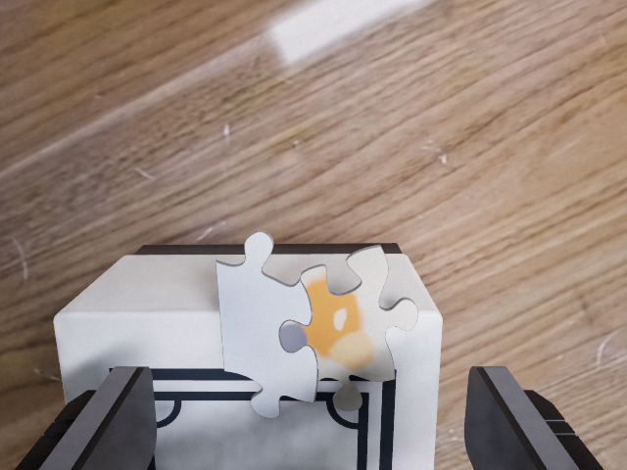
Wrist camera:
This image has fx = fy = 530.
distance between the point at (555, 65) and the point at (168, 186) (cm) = 17.0
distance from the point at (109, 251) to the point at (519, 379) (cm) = 20.2
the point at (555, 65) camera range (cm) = 21.5
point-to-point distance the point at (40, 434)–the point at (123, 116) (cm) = 16.4
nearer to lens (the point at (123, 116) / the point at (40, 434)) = point at (123, 116)
